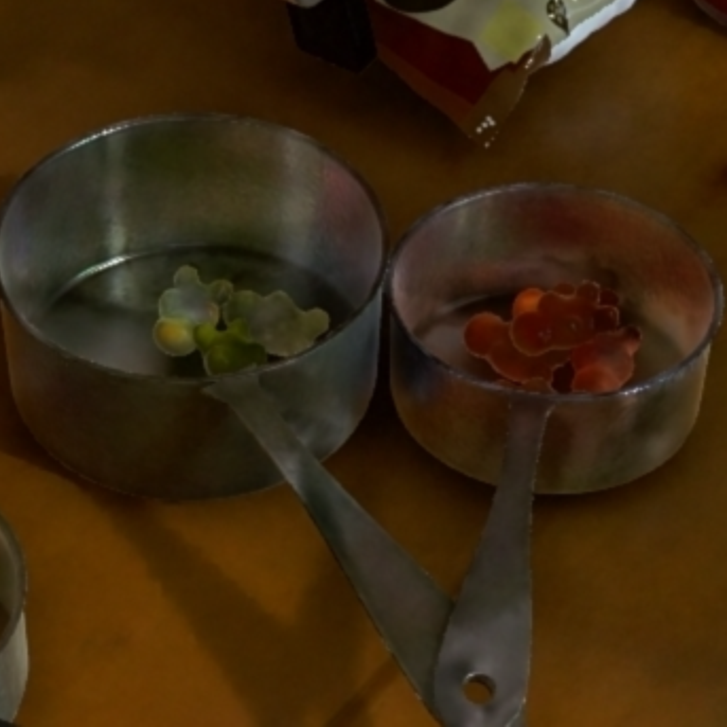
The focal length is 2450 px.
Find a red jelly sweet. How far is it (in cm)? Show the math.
Location: (564, 314)
Endpoints: (511, 333), (612, 305)
Size in the image = √((612 - 511)² + (333 - 305)²) = 105 px
Real size ≈ 2.3 cm
Depth = focal length · real size / size in the image = 2450 · 2.3 / 105 = 53.7 cm
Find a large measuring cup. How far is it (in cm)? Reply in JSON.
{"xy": [79, 287], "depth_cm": 56.5}
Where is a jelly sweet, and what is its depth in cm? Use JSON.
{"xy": [183, 299], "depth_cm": 54.7}
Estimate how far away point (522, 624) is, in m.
0.451
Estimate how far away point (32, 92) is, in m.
0.625
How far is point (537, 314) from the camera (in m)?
0.530
